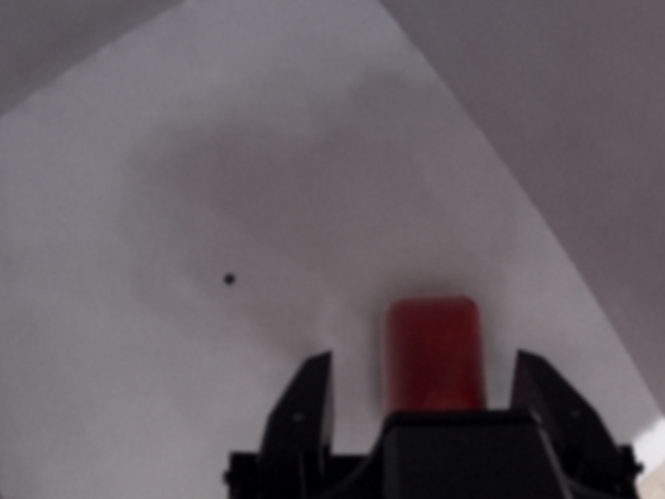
Q: If the gripper moves 5 centimetres in the direction it points, is it still short of the point at (x=66, y=337), or not? Return a boolean.
A: false
Q: How does the arm need to move the fingertips, in the gripper frame, to reach the point at (x=343, y=11)? Reply in plain English.
A: That's 3 centimetres to the left, 12 centimetres up and 11 centimetres forward.
Q: How far to the side of the end effector does the point at (x=66, y=337) lie? Reply in plain English.
A: Looks like 13 centimetres to the left.
Q: Would you need to slide right to line up with the point at (x=641, y=305)? Return a boolean.
A: true
